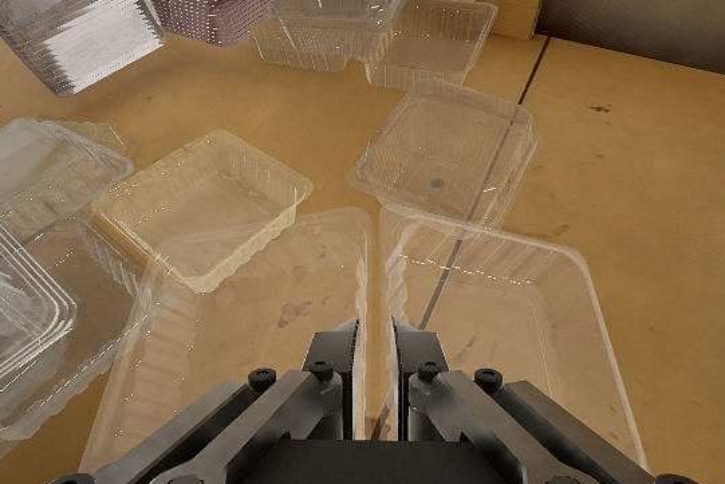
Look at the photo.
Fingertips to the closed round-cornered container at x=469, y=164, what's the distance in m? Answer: approx. 0.122 m
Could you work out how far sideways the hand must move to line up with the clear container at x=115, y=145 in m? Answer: 0.201 m left
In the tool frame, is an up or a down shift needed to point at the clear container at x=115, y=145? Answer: up
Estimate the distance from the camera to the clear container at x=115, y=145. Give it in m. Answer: approx. 0.335 m
